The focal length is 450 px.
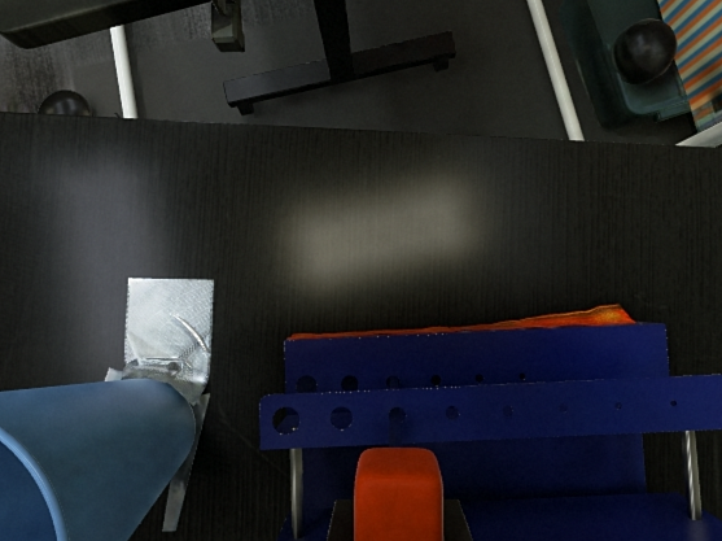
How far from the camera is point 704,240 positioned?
0.812ft

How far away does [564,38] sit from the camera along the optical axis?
4.052 ft

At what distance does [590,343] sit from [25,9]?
479mm

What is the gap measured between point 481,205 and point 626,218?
0.083 meters

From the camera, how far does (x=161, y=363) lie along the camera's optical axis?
256mm

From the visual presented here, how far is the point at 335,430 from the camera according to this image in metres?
0.173

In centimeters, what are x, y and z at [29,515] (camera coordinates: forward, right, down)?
(20.0, -14.4, 10.6)

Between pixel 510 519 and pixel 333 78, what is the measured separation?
3.669 ft

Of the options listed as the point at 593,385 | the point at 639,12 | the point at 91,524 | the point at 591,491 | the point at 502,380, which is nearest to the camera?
the point at 91,524

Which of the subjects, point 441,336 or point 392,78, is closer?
point 441,336

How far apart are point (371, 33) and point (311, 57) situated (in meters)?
0.180

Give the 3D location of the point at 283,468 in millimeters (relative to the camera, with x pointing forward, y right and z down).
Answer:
(249, -43, 110)

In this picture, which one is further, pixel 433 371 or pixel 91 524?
pixel 433 371

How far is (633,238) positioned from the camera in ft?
0.818

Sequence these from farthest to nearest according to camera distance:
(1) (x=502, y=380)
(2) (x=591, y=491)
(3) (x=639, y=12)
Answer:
(3) (x=639, y=12) → (2) (x=591, y=491) → (1) (x=502, y=380)

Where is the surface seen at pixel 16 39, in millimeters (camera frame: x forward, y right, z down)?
(382, -281, -188)

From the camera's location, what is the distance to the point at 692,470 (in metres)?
0.186

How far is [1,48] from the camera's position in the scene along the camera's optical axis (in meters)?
1.302

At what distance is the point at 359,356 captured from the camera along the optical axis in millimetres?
223

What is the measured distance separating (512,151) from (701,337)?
0.150 m

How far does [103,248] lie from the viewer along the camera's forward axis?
262 millimetres

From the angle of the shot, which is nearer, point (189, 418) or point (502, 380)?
point (502, 380)

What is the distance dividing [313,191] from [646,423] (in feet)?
0.641
